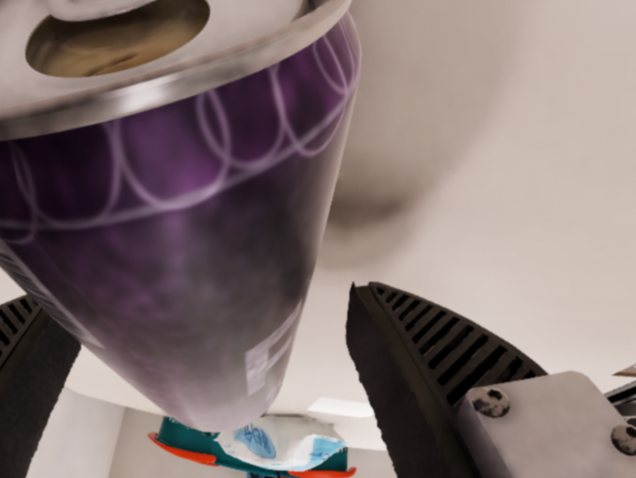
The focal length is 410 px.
### Quick one: depth of the light blue packet @ (286,453)?
Options: 38 cm | 81 cm
38 cm

### How far is the surface at (376,293) from me, looking through this camera?
Options: 12 cm | 7 cm | 19 cm
12 cm

### I want to know how far the purple can @ (183,82) is from the camera.
Options: 2 cm | 1 cm
2 cm

### how far the surface at (429,344) from the purple can @ (183,82)
Options: 26 cm | 15 cm | 45 cm | 9 cm
9 cm

### How far back from the lens is the surface at (428,210)?
Options: 11 cm | 7 cm
11 cm

### Please report the distance between the lens and the surface at (511,417).
Options: 11 cm | 6 cm
6 cm

### Tell me if the surface at (143,40) is beyond 1.8 cm from the camera.
Options: Yes | No
Yes

### which one closer to camera, the surface at (619,164) or the surface at (503,218)?
Options: the surface at (619,164) | the surface at (503,218)
the surface at (619,164)

